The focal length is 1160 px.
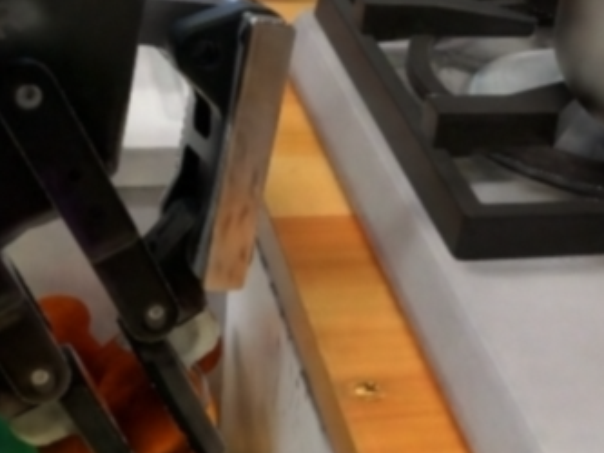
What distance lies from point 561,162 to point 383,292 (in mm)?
53

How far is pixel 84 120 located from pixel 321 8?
13.8 centimetres

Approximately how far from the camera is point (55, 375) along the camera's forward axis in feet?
0.81

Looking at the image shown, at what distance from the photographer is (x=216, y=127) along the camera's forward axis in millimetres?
243

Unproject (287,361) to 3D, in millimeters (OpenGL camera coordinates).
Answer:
(-3, -31, -267)

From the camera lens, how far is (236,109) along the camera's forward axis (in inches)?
9.27

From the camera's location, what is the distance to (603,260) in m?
0.26

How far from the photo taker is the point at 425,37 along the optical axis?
0.33 metres

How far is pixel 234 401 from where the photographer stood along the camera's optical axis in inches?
13.43

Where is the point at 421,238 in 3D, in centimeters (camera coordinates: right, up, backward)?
(2.7, -0.3, -25.7)

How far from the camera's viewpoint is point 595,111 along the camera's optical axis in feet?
0.84

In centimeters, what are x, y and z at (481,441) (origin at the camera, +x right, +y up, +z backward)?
(3.4, -4.0, -21.4)

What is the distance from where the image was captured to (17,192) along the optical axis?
231 millimetres

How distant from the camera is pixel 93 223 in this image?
0.23 m

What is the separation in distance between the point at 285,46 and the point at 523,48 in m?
0.14
